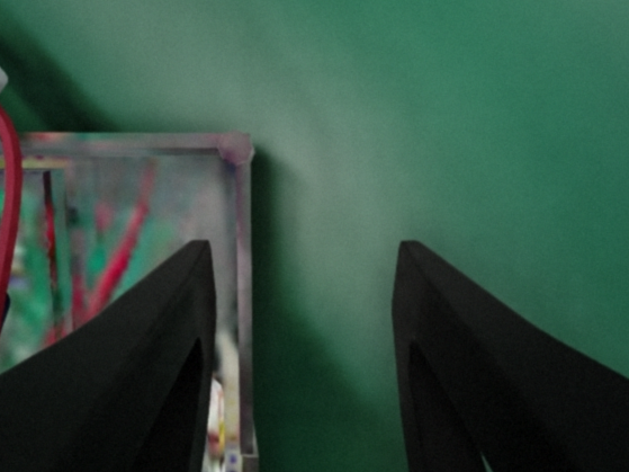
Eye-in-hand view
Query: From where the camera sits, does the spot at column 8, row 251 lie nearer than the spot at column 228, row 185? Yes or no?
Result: yes
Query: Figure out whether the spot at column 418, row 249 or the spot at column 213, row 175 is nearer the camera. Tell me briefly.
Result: That would be the spot at column 418, row 249.
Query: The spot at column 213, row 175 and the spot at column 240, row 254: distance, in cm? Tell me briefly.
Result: Around 2.3 centimeters, point to point.
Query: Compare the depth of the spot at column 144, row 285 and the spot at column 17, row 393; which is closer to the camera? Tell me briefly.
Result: The nearer one is the spot at column 17, row 393.
